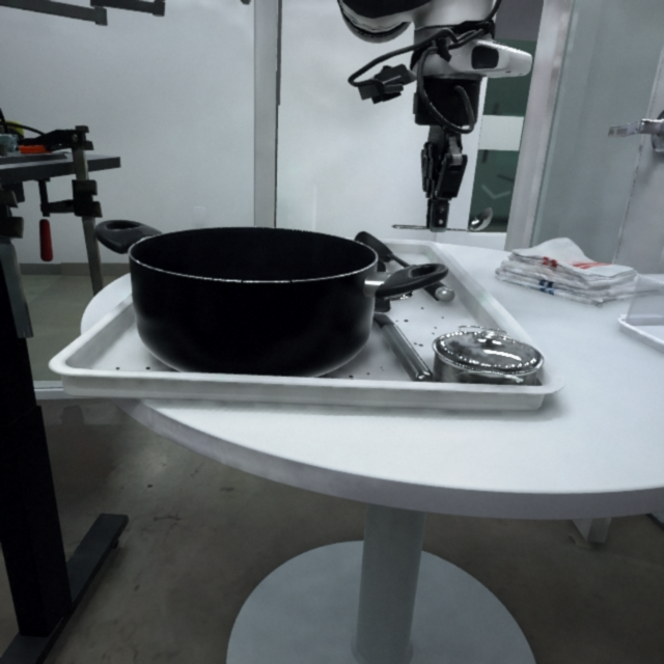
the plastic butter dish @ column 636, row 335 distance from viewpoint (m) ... 0.67
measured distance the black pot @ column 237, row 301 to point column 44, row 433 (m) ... 0.65
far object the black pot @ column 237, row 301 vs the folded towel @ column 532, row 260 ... folded towel
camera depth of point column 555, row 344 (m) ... 0.65
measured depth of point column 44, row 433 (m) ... 0.91
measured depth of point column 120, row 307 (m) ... 0.62
